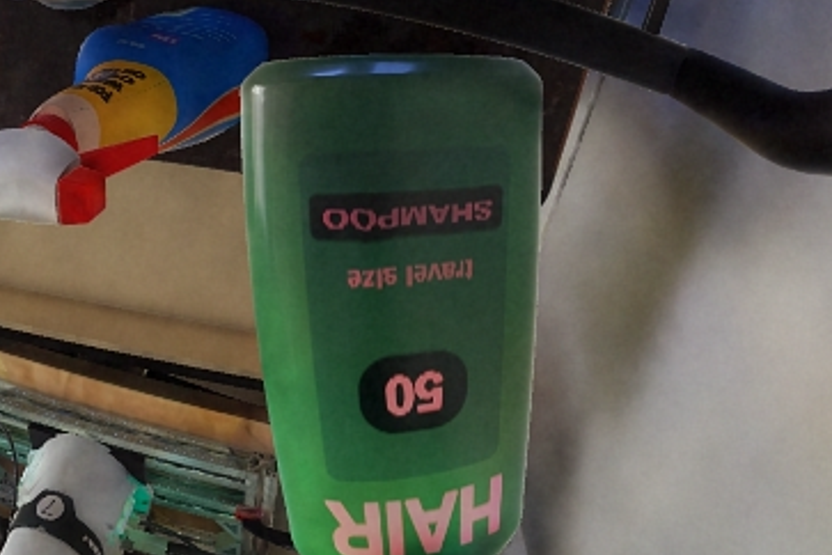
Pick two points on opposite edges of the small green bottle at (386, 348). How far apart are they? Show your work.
Physical size ~ 3.9 cm
Edges: (259, 348), (534, 348)
Apparent size = 534 - 259 = 275 px
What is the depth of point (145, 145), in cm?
22.1
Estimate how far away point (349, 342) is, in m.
0.075
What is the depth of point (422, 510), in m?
0.089
